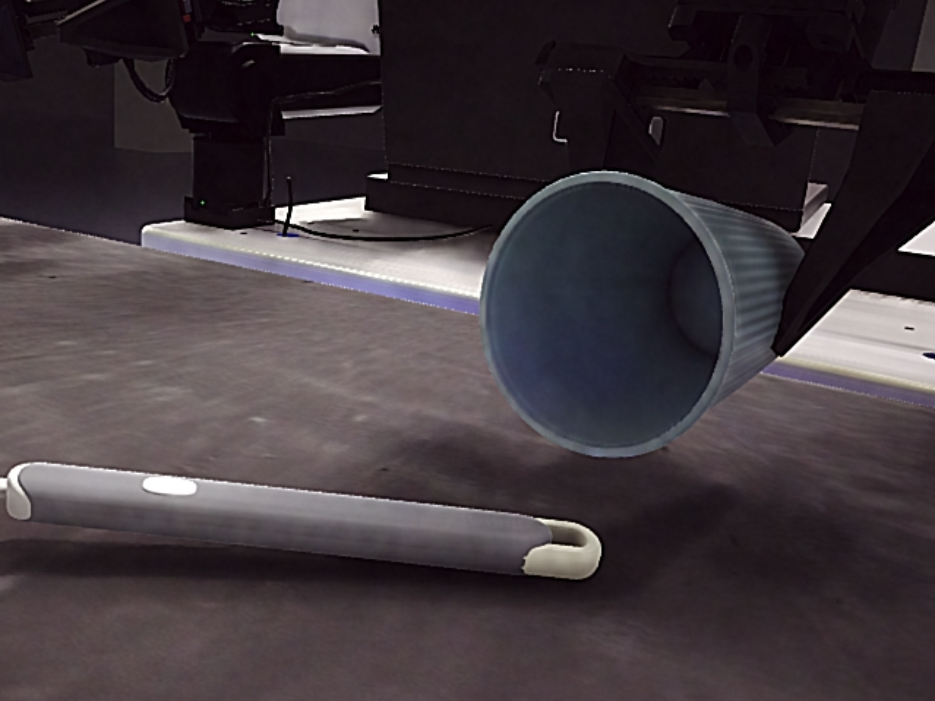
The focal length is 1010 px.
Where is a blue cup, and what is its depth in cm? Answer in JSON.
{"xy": [637, 359], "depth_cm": 36.6}
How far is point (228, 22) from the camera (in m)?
0.770
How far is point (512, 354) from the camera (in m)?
0.331
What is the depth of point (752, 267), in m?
0.293
